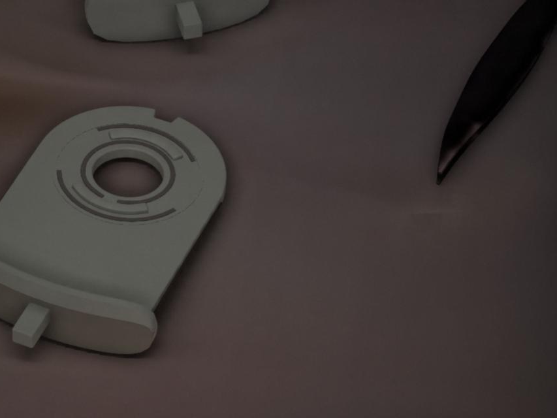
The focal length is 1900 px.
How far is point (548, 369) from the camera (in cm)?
51.7
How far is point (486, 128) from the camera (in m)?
0.572
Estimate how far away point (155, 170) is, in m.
0.559
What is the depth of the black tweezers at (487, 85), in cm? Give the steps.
Real size: about 1.4 cm
Edges: (471, 74), (508, 100)
Apparent size = sqrt((508 - 471)^2 + (100 - 74)^2) = 45 px
Depth = focal length * real size / apparent size = 1900 * 1.4 / 45 = 59.1 cm
